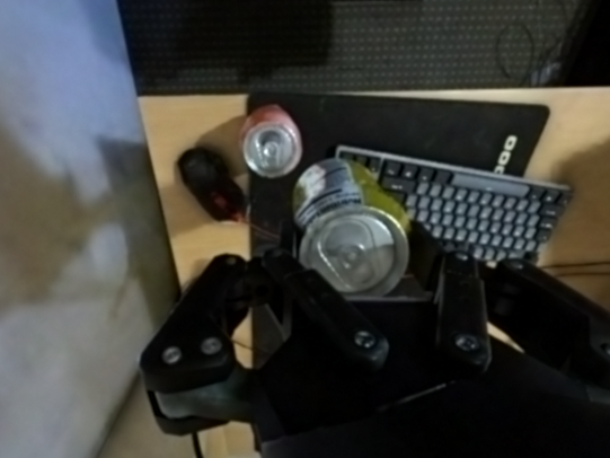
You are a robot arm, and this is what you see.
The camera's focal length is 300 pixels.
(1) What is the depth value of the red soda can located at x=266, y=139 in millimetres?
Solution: ~309mm
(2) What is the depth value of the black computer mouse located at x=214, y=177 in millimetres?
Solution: ~399mm
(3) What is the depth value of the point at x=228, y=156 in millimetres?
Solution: ~423mm
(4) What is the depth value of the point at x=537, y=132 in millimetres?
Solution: ~439mm
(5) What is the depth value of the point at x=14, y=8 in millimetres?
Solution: ~571mm
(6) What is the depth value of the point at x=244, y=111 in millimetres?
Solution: ~402mm
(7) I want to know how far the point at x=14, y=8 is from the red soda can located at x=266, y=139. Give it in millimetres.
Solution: ~673mm
